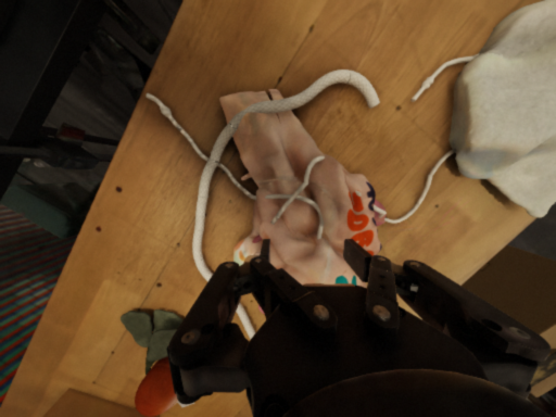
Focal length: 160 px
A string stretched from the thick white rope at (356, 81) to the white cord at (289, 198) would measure 17.3 centimetres.
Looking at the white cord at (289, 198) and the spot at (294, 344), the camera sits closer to the spot at (294, 344).
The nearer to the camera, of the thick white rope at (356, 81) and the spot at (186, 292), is the thick white rope at (356, 81).
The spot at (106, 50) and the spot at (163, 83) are 7.8 centimetres apart.
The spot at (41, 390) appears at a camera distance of 34.9 centimetres.
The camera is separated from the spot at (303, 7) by 19.7 centimetres.
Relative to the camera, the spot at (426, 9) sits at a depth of 19.7 centimetres.
